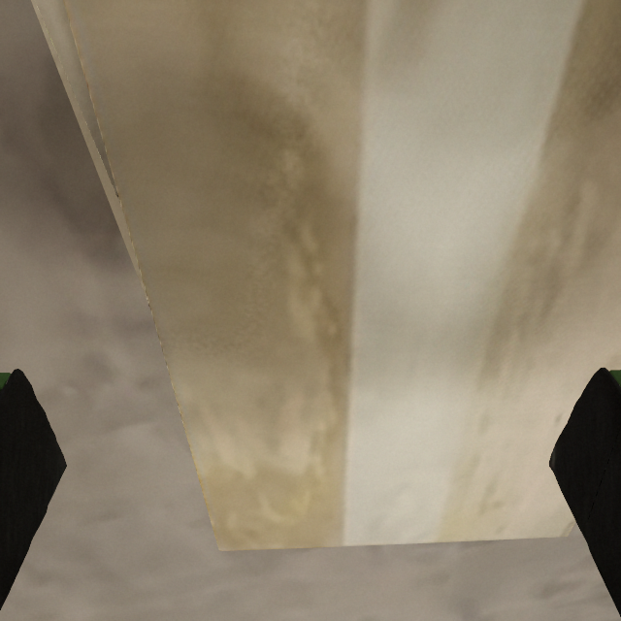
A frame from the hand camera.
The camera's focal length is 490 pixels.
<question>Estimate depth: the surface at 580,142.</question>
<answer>174 millimetres</answer>
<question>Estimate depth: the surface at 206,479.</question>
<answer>290 millimetres</answer>
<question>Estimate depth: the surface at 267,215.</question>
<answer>187 millimetres</answer>
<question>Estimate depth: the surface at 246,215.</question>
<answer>187 millimetres</answer>
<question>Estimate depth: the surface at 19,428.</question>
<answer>74 millimetres</answer>
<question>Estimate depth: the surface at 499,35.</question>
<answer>152 millimetres</answer>
